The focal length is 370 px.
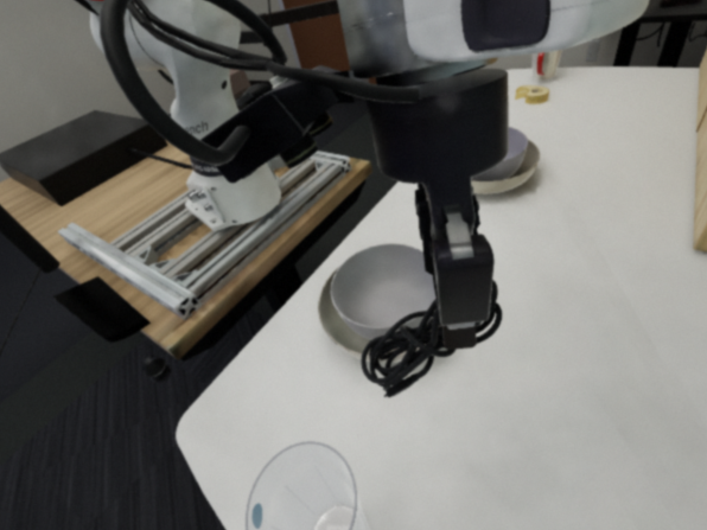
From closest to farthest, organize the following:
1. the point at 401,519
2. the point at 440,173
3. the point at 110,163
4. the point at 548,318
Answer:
the point at 440,173, the point at 401,519, the point at 548,318, the point at 110,163

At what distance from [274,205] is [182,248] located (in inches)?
9.12

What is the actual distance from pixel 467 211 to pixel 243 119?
11.6 centimetres

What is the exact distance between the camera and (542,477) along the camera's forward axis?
424mm

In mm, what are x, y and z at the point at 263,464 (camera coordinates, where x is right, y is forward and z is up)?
(-114, 496, -251)

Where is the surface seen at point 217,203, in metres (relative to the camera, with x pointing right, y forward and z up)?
(-0.256, 0.697, 0.120)

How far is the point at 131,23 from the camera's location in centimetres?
50.2

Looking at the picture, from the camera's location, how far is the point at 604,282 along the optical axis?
575mm

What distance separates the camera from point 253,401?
560mm

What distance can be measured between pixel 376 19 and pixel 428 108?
0.043m

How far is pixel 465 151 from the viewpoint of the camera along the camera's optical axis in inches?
6.91

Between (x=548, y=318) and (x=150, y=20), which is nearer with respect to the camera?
(x=150, y=20)

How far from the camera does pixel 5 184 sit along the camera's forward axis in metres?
1.266

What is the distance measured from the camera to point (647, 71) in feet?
3.381

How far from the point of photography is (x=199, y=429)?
0.546 metres

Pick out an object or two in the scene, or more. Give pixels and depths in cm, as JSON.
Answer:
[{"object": "black cable", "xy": [434, 342], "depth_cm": 26.3}]

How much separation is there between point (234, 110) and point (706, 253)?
807mm

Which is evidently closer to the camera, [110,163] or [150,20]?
[150,20]
